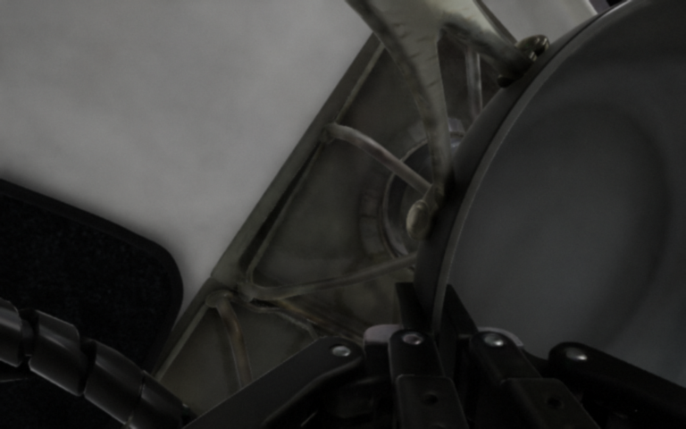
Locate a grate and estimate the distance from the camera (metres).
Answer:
(265, 294), 0.244 metres

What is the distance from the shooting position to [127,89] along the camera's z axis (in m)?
0.225

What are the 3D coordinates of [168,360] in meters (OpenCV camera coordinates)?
(-0.094, 0.079, 0.258)

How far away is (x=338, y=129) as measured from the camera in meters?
0.252

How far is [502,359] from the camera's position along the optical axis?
113 millimetres

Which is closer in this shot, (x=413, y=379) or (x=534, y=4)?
(x=413, y=379)

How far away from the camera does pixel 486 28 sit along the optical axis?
4.43 inches

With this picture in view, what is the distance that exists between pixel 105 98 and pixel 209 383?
0.584 ft

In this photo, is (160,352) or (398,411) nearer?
(398,411)

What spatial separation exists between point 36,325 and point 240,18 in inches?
7.11

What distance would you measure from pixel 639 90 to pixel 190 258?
0.228 m

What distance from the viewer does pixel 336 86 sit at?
0.868 feet

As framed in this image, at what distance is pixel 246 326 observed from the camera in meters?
0.300

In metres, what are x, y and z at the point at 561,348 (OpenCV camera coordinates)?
(0.055, 0.033, 0.120)

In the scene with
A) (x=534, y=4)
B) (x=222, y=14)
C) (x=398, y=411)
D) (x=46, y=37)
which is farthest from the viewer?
(x=534, y=4)

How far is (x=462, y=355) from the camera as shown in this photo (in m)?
0.130

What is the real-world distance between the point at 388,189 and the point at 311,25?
110 mm

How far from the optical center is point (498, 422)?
10.4 centimetres
